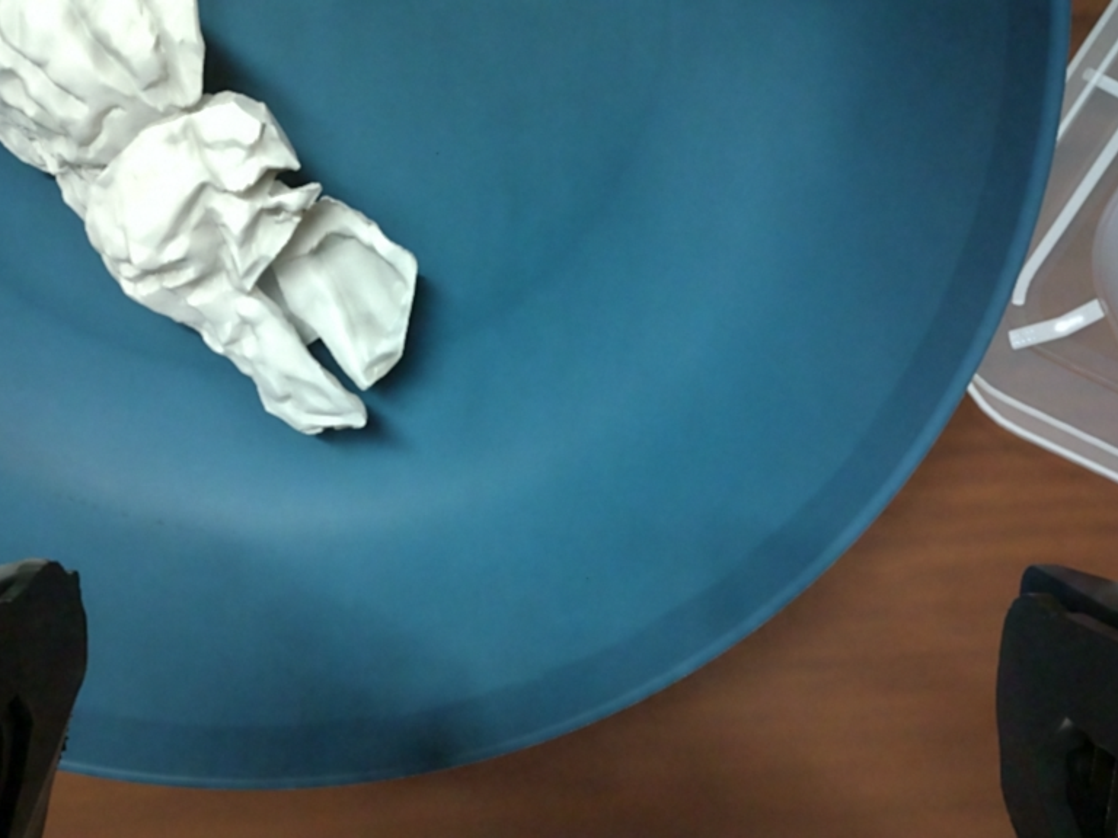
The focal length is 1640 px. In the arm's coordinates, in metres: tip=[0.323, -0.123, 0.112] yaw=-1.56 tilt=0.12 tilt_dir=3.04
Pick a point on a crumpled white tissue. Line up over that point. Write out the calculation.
Crumpled white tissue: pixel (130, 112)
Where the gripper would land: (551, 100)
Gap right in the image ≈ -0.052 m
Gap up in the image ≈ 0.009 m
Image right, in the arm's axes = (cos(yaw), sin(yaw)) = (cos(-1.56), sin(-1.56)) = (0.011, -1.000)
Image up, in the arm's axes = (-sin(yaw), cos(yaw)) = (1.000, 0.011)
Move = gap right × image right + gap up × image up = -0.052 × (0.011, -1.000) + 0.009 × (1.000, 0.011) = (0.008, 0.052) m
Target = tip + move = (0.323, -0.123) + (0.008, 0.052) = (0.331, -0.071) m
Distance to move = √(0.008² + 0.052²) = 0.053 m
Already lined up (within 0.02 m)? 0.053 ≥ 0.02, so no
